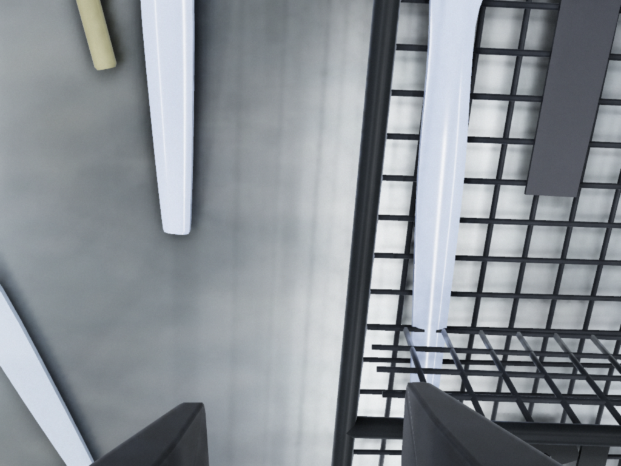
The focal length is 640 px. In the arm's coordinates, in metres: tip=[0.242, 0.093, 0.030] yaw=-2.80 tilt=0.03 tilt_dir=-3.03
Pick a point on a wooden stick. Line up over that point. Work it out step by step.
Wooden stick: at (96, 16)
Where the gripper would land: (298, 225)
Offset right in the image ≈ -0.041 m
Offset up in the image ≈ 0.048 m
Image right, in the arm's axes = (cos(yaw), sin(yaw)) = (cos(-2.80), sin(-2.80)) = (-0.942, -0.335)
Image up, in the arm's axes = (-sin(yaw), cos(yaw)) = (0.335, -0.942)
Move = offset right * image right + offset up * image up = -0.041 * (-0.942, -0.335) + 0.048 * (0.335, -0.942) = (0.055, -0.031) m
Goal = tip + move = (0.242, 0.093) + (0.055, -0.031) = (0.297, 0.062) m
Distance to move = sqrt(0.055^2 + (-0.031)^2) = 0.063 m
Lined up before the move (within 0.02 m)? 0.063 >= 0.02, so no
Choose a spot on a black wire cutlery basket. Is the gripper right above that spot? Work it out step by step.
Black wire cutlery basket: at (578, 93)
Where the gripper would land: (298, 225)
Offset right in the image ≈ 0.061 m
Offset up in the image ≈ 0.032 m
Image right, in the arm's axes = (cos(yaw), sin(yaw)) = (cos(-2.80), sin(-2.80)) = (-0.942, -0.335)
Image up, in the arm's axes = (-sin(yaw), cos(yaw)) = (0.335, -0.942)
Move = offset right * image right + offset up * image up = 0.061 * (-0.942, -0.335) + 0.032 * (0.335, -0.942) = (-0.047, -0.051) m
Goal = tip + move = (0.242, 0.093) + (-0.047, -0.051) = (0.195, 0.042) m
Distance to move = sqrt((-0.047)^2 + (-0.051)^2) = 0.069 m
Lined up (within 0.02 m)? 0.069 >= 0.02, so no
